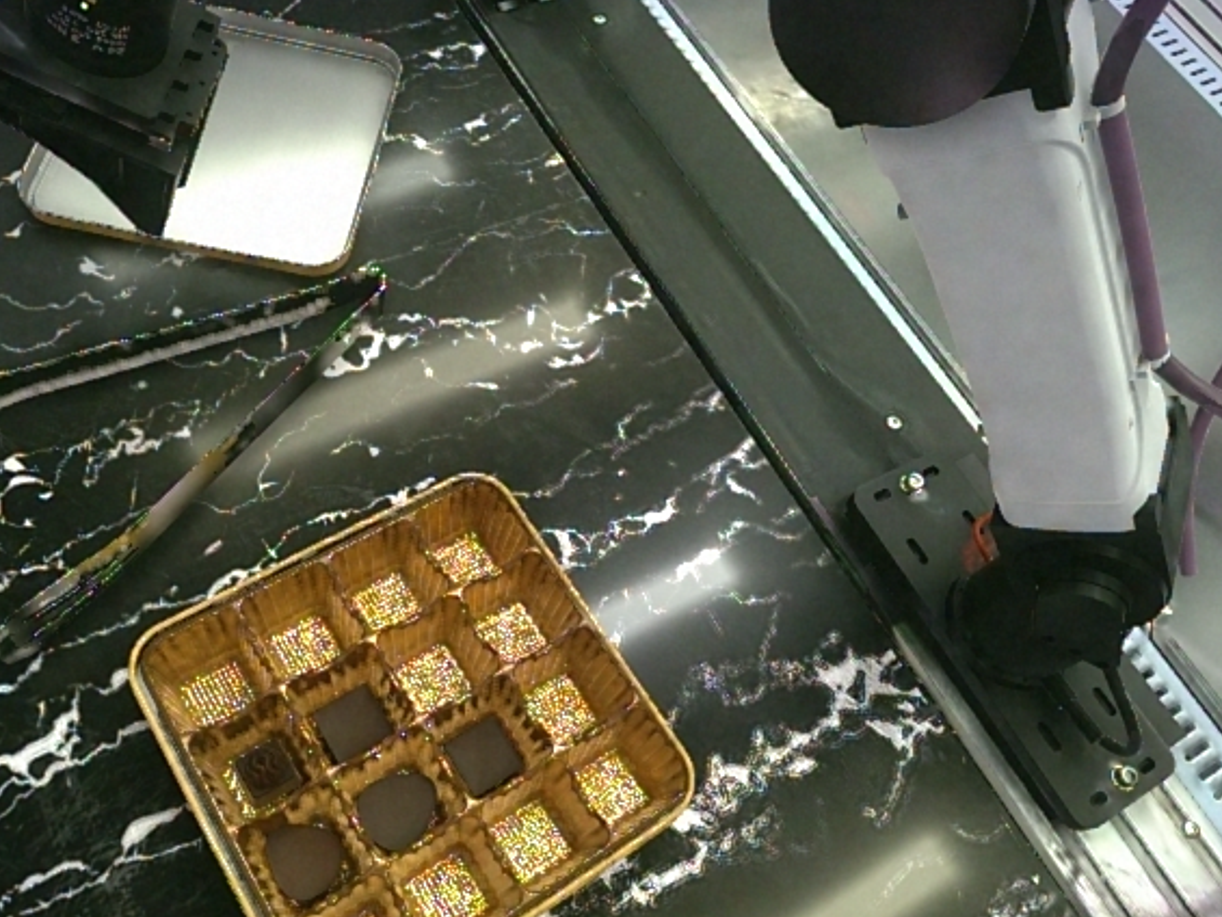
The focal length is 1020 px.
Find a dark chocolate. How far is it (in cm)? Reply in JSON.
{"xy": [271, 764], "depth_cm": 43.4}
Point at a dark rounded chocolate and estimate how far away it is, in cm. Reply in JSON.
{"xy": [290, 848], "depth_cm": 42.5}
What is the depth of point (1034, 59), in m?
0.260
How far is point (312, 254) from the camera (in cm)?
58.9
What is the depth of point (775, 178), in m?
0.661
